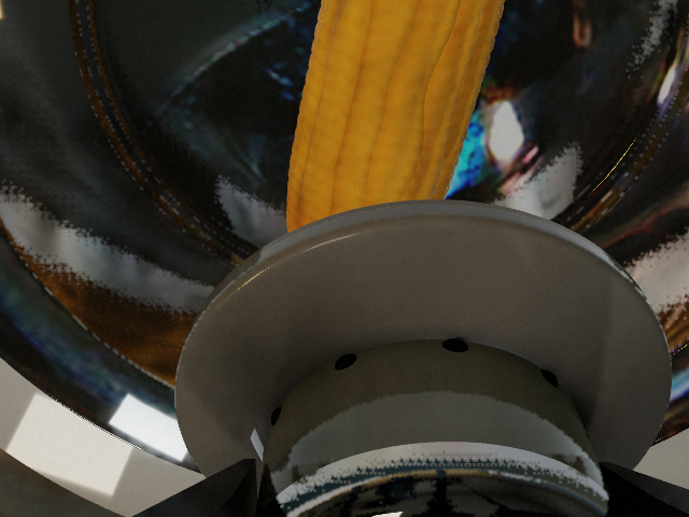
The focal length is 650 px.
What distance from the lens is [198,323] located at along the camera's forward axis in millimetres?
83

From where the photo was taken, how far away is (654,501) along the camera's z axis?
0.221 ft

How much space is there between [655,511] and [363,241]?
42 millimetres

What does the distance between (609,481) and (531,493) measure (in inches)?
0.95

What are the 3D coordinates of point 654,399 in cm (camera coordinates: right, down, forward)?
(4.2, 1.9, 8.8)

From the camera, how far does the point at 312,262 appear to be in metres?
0.075

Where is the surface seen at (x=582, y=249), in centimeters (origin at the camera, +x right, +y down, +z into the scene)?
(2.8, -0.1, 7.5)

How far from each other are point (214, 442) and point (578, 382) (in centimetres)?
5.0

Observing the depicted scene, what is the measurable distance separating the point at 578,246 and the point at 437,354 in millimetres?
21

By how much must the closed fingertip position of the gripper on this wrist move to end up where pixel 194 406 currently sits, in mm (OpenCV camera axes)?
(-31, -8, 5)

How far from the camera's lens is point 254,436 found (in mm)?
88

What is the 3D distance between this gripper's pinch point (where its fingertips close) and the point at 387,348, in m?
0.021

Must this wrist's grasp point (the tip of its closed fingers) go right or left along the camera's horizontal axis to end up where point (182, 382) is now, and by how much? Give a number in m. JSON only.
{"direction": "left", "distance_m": 0.032}

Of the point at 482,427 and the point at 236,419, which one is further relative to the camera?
the point at 236,419

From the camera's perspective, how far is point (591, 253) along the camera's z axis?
0.076m

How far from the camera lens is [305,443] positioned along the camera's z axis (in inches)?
2.81

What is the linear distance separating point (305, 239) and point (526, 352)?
3.0 cm

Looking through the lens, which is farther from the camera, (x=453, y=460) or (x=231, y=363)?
(x=231, y=363)

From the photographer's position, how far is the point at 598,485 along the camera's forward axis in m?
0.067

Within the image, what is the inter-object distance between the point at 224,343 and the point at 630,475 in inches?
2.02

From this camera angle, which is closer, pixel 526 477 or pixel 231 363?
pixel 526 477

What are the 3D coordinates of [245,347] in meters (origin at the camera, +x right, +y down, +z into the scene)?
(-0.012, 0.011, 0.081)

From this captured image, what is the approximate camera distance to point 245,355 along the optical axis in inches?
3.21

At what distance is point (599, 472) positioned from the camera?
0.072 m
